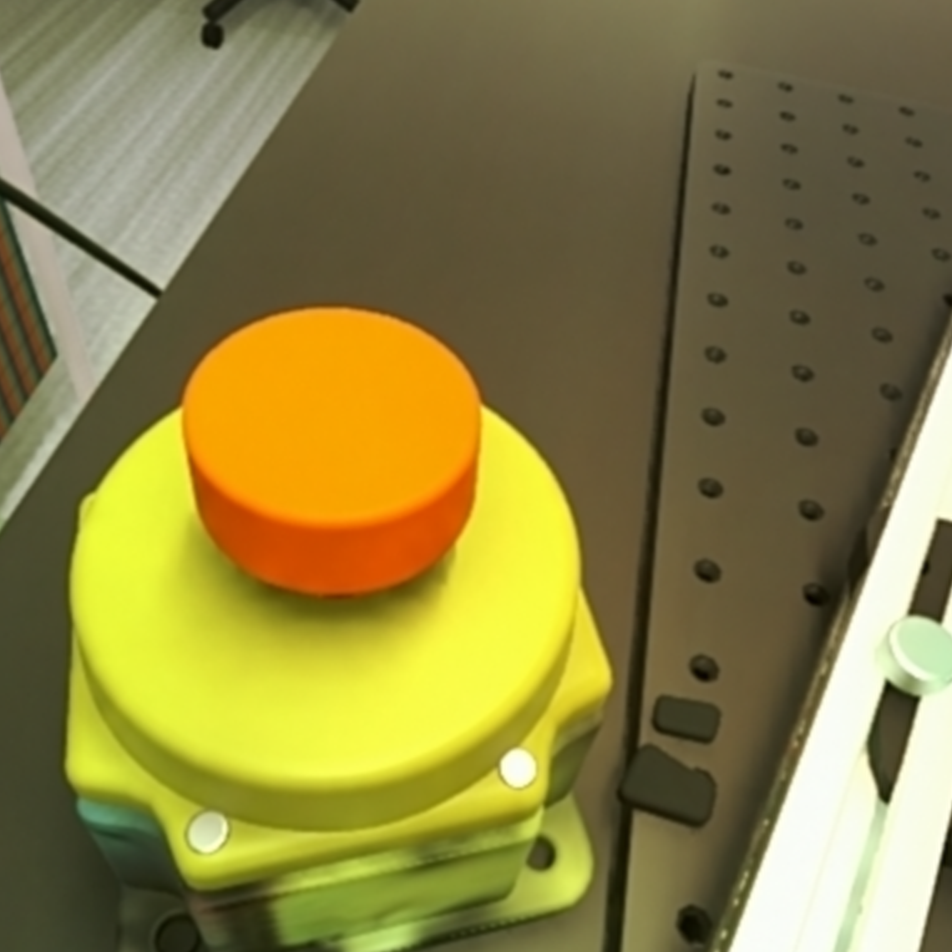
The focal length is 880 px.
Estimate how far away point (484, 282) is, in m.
0.282
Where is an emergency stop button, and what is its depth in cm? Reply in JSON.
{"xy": [320, 566], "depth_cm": 11.0}
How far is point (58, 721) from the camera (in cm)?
17.7
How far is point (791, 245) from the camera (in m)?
0.295
